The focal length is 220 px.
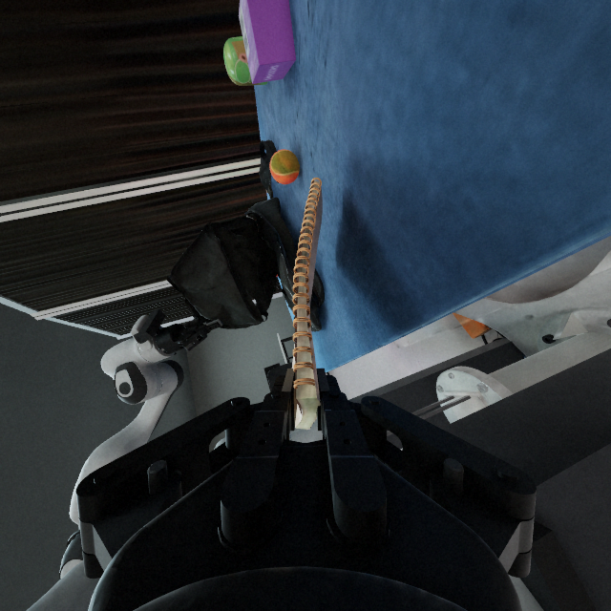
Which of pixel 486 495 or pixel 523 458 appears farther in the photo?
pixel 523 458

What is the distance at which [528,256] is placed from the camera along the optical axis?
0.320ft

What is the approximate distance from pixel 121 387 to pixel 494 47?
78.9 cm

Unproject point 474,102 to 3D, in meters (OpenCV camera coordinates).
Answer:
(0.077, -0.092, 0.100)

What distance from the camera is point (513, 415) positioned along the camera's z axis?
0.814ft

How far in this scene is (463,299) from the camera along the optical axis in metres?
0.136

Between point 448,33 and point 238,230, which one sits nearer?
point 448,33

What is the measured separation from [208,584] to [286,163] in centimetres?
38.9

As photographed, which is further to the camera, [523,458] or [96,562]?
[523,458]

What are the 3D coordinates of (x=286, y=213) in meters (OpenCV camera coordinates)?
(-0.045, -0.222, 0.528)

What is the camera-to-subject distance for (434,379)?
0.662m

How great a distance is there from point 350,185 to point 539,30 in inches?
5.94

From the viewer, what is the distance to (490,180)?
0.338 feet

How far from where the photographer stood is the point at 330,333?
46.5 cm

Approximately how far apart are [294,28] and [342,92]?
0.426ft

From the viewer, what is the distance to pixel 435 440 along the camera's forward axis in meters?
0.077

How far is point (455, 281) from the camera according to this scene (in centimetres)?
13.7
